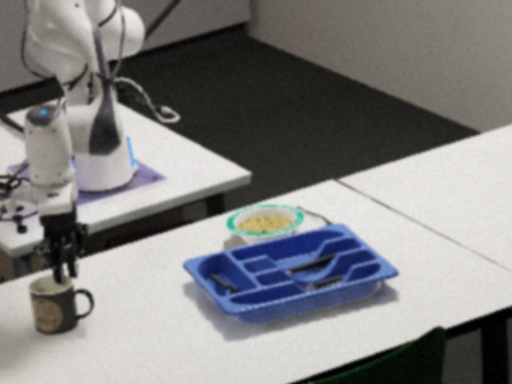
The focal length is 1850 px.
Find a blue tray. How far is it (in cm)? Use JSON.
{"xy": [263, 298], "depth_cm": 354.9}
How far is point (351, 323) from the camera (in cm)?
346.9
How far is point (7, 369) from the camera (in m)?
3.506
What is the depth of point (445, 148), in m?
4.157
